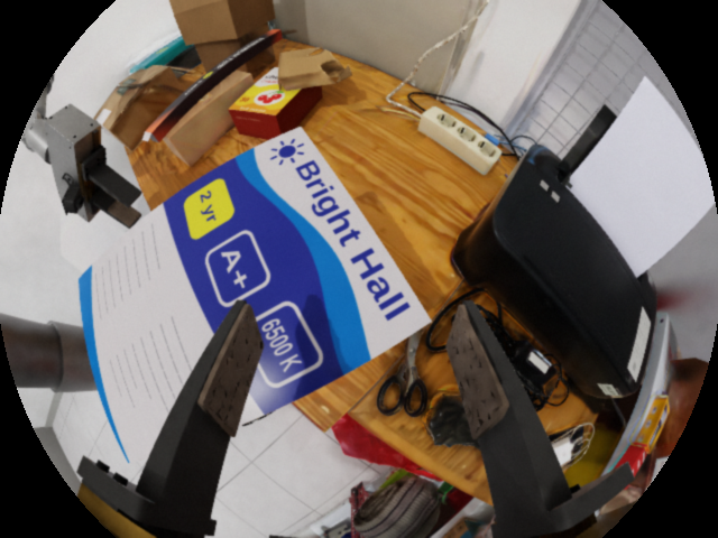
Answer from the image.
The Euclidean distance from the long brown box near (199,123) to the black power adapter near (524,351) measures 63 centimetres.
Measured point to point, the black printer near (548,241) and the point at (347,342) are 25 centimetres apart.
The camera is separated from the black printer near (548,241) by 23 centimetres.
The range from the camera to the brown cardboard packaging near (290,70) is 33 centimetres.
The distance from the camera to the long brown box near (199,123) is 33 centimetres.
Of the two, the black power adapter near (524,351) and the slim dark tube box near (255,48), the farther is the slim dark tube box.
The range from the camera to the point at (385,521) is 45 centimetres.
